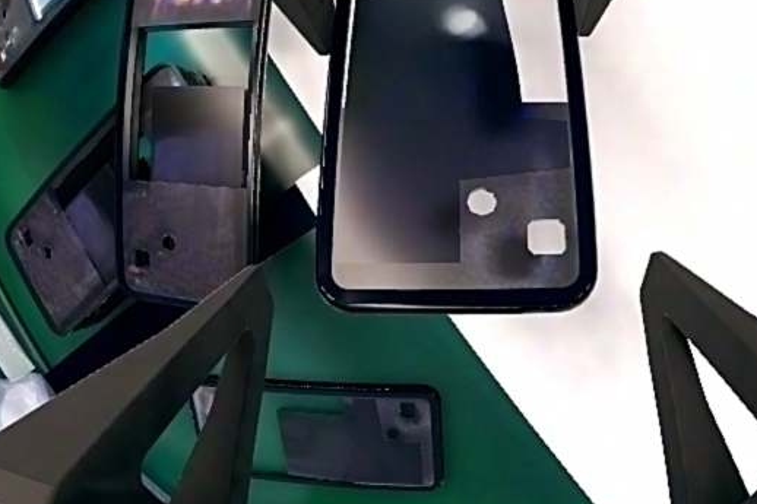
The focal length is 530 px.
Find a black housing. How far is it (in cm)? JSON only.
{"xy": [455, 76], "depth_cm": 14.2}
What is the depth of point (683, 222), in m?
0.26
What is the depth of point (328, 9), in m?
0.14
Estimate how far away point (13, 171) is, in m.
0.29
